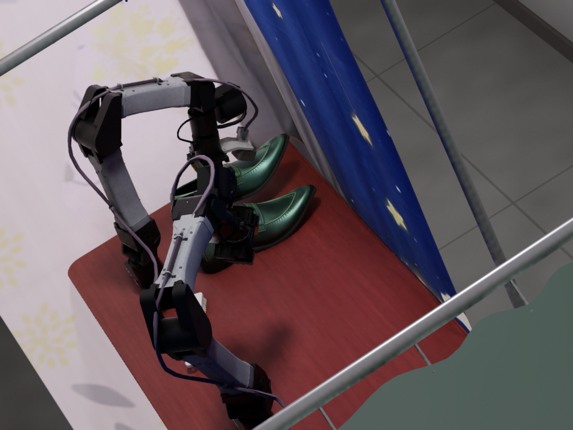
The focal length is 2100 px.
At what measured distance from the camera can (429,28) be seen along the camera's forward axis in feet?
20.180

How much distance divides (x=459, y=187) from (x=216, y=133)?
1274 mm

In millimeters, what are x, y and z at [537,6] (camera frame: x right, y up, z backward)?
(696, 576, -5803)

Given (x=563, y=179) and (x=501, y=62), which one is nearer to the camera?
(x=563, y=179)

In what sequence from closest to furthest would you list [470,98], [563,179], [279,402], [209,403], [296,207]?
1. [279,402]
2. [209,403]
3. [296,207]
4. [563,179]
5. [470,98]

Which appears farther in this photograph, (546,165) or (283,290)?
(546,165)

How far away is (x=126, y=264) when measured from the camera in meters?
4.522

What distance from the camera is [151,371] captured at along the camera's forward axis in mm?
4257

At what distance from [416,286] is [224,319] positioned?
420 mm

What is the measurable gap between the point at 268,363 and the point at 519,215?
4.624 feet

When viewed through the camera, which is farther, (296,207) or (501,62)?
(501,62)

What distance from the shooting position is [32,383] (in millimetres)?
5607

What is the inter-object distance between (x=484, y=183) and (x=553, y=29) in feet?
1.783

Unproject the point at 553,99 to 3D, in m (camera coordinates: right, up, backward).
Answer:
(0.723, 0.312, -5.672)

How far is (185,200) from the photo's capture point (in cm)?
381.6

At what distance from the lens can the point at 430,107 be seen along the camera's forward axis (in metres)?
3.492

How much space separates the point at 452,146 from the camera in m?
3.544

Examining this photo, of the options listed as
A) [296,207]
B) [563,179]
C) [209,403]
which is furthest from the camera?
[563,179]

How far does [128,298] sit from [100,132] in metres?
0.436

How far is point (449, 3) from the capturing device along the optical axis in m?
6.211

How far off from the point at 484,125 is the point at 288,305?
1.608m

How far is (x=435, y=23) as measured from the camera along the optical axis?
616.1 cm

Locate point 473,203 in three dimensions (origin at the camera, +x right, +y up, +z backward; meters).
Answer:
(0.323, 0.020, -3.621)
